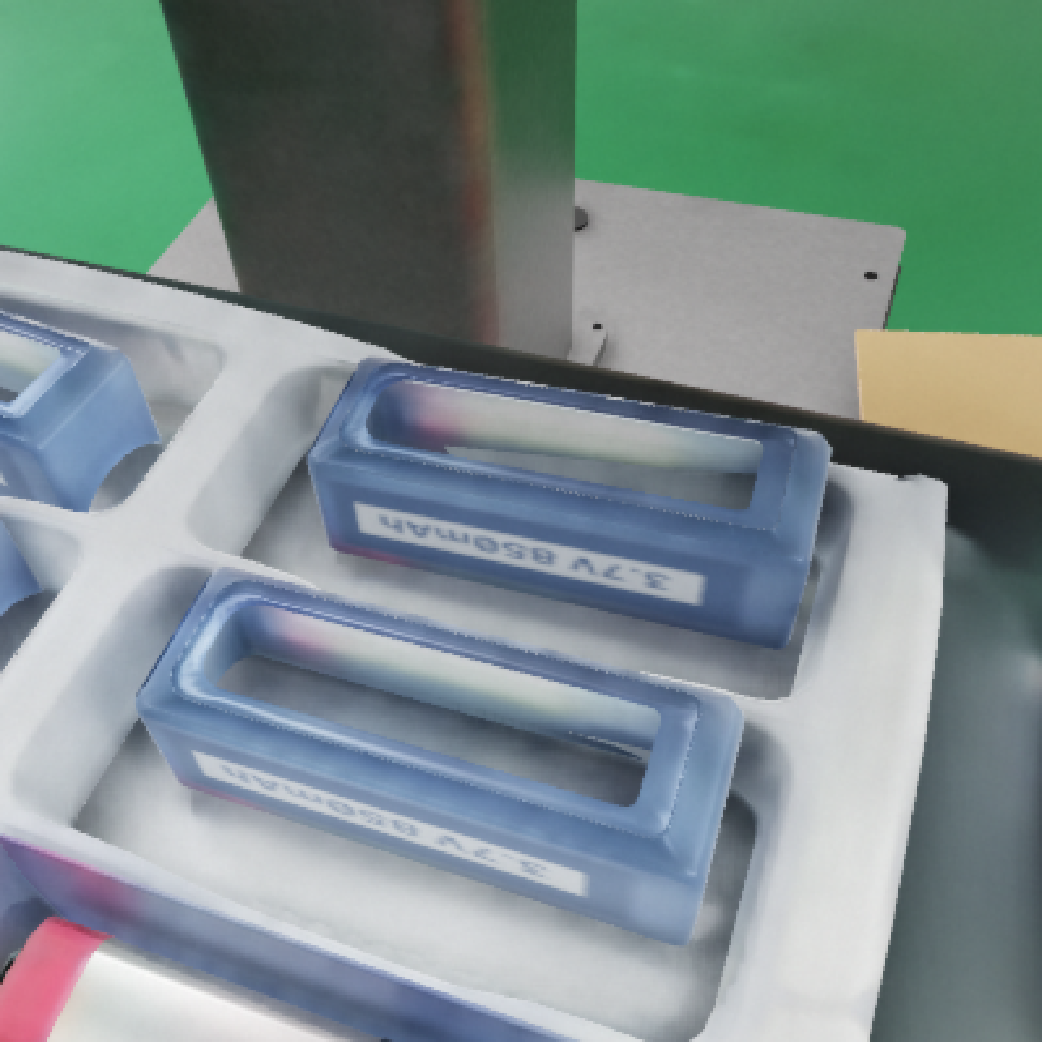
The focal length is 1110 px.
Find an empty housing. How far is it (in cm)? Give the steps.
Location: (228, 748)
Edges: (146, 677), (720, 825)
Span in the image = sqrt((720 - 146)^2 + (825 - 677)^2) = 593 px
Real span ≈ 7.8 cm
Depth = focal length * real span / span in the image = 1110 * 7.8 / 593 = 14.6 cm
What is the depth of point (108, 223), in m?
1.59
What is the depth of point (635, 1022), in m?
0.14
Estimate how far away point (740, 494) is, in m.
0.18
